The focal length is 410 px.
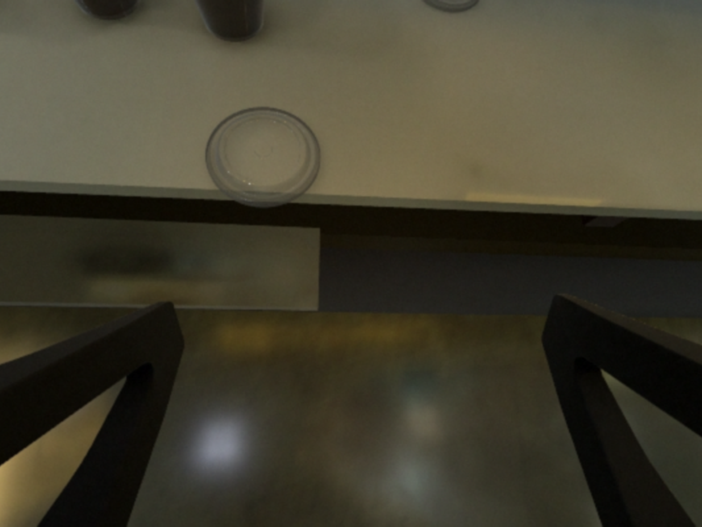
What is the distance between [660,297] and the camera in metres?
0.957

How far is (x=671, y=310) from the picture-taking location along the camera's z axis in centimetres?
110.6

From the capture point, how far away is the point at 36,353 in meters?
0.065

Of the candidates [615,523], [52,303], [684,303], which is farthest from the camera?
[684,303]

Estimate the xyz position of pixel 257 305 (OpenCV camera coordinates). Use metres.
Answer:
(-0.097, 0.043, 0.427)

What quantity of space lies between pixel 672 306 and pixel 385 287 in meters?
0.803

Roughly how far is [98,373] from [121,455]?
20mm

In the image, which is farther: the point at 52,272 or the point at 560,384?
the point at 52,272

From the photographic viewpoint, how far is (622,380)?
0.225 feet

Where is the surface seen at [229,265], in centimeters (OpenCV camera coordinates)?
(-12.9, 0.2, 43.7)

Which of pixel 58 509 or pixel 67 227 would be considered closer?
pixel 58 509

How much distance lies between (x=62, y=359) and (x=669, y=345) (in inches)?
3.63

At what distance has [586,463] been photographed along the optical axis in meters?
0.080

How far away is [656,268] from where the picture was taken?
29.11 inches

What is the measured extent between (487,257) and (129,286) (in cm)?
52.8

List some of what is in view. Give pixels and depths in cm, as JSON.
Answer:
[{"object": "clear plastic lid", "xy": [262, 185], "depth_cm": 32.4}]

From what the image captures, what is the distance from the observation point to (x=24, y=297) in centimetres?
40.6

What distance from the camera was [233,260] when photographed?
439 mm
